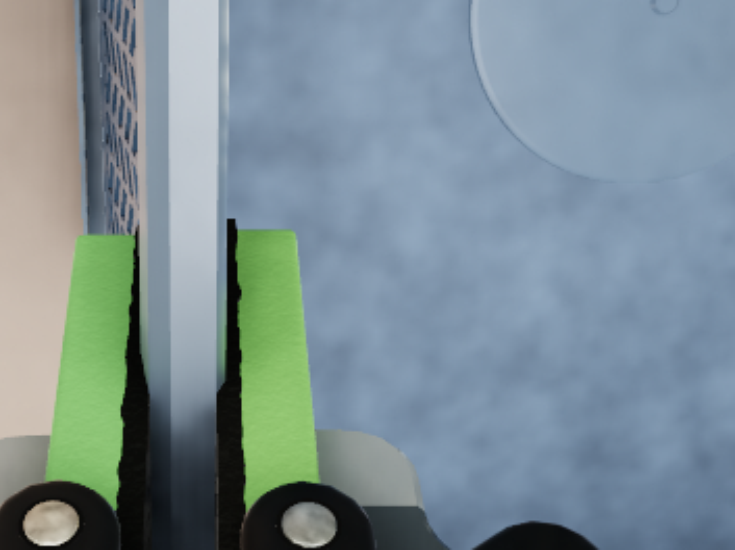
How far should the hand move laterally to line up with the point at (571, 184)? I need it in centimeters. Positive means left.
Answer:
-7.8
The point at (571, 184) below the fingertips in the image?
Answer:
no
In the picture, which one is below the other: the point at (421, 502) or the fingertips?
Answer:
the point at (421, 502)
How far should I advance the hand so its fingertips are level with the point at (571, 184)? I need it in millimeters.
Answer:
98
